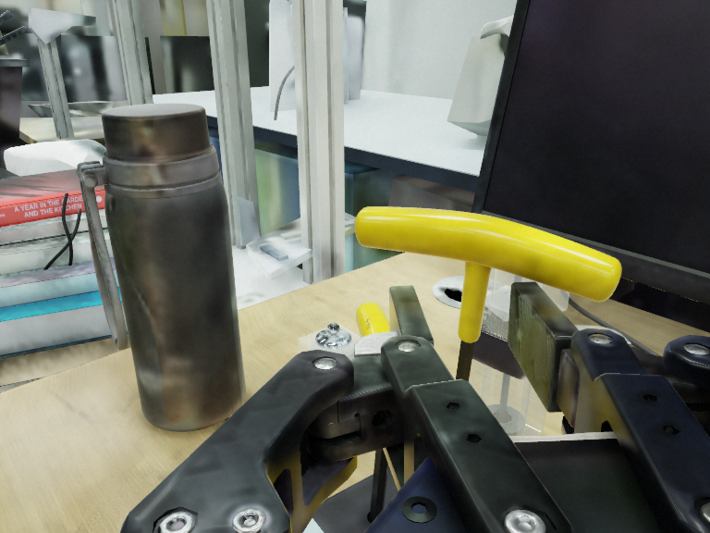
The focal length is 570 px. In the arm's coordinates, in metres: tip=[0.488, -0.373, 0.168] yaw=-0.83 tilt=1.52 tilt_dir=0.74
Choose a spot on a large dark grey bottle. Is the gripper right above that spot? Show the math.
Large dark grey bottle: at (189, 262)
Where the gripper would land: below the picture
Offset right in the picture ≈ -0.139 m
Offset up in the picture ≈ 0.200 m
Picture right, in the arm's axes = (cos(yaw), sin(yaw)) = (cos(-0.83), sin(-0.83)) = (0.675, -0.738)
Picture up, in the arm's axes = (-sin(yaw), cos(yaw)) = (0.738, 0.675)
Move = offset right × picture right + offset up × picture up = -0.139 × (0.675, -0.738) + 0.200 × (0.738, 0.675) = (0.054, 0.238) m
New position = tip + move = (0.488, -0.373) + (0.054, 0.238) = (0.542, -0.135) m
Distance to move = √(0.054² + 0.238²) = 0.244 m
Lined up (within 0.02 m)? 0.244 ≥ 0.02, so no
